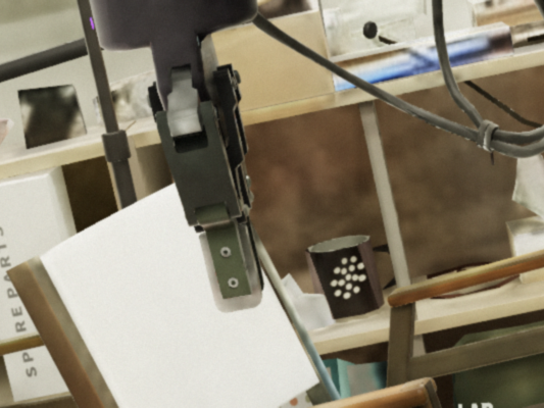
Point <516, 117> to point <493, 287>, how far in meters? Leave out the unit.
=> 0.24
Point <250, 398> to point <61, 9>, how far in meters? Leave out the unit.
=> 0.88
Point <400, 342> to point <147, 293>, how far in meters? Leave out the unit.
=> 0.35
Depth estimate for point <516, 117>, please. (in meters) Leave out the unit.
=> 2.43
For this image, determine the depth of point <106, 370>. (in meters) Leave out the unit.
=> 1.86
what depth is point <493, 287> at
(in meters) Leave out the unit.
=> 2.47
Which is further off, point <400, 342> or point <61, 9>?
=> point <61, 9>
